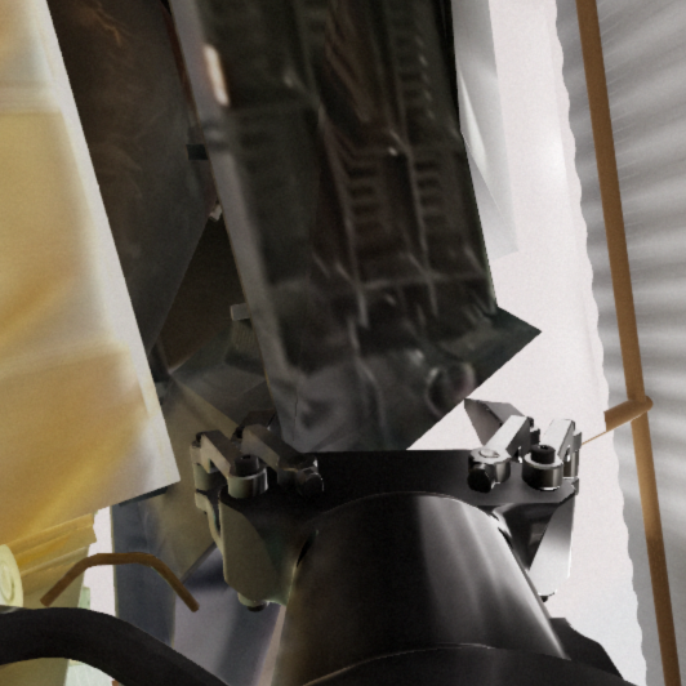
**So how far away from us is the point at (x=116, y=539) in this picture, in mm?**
Around 414 millimeters.

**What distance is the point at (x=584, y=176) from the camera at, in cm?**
Around 164.9 centimeters.

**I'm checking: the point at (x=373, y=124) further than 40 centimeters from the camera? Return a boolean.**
False

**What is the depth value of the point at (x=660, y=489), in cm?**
Around 165.3 centimeters.

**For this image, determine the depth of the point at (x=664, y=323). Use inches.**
Around 59.3 inches.

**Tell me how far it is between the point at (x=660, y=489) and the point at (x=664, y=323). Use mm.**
Around 651 millimeters.

